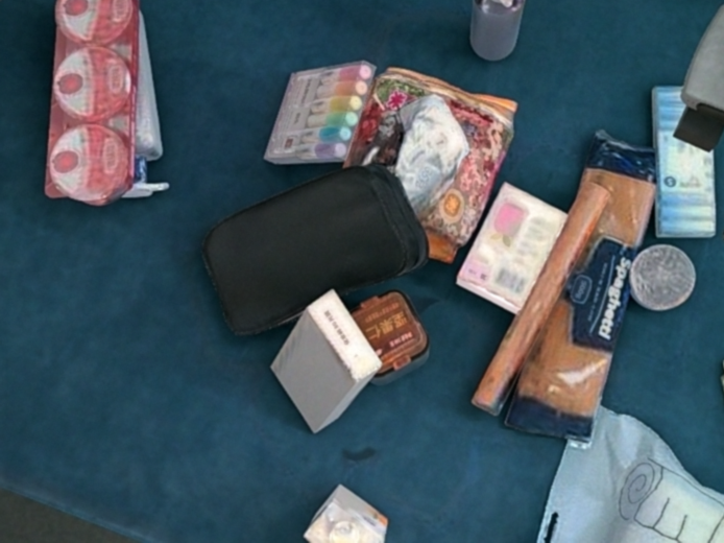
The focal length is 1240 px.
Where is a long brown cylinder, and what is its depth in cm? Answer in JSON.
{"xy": [507, 366], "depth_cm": 113.3}
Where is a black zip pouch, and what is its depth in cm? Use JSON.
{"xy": [319, 215], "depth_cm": 109.2}
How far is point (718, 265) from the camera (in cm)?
118.3
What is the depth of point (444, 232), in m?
1.118
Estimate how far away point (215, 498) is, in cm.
115.9
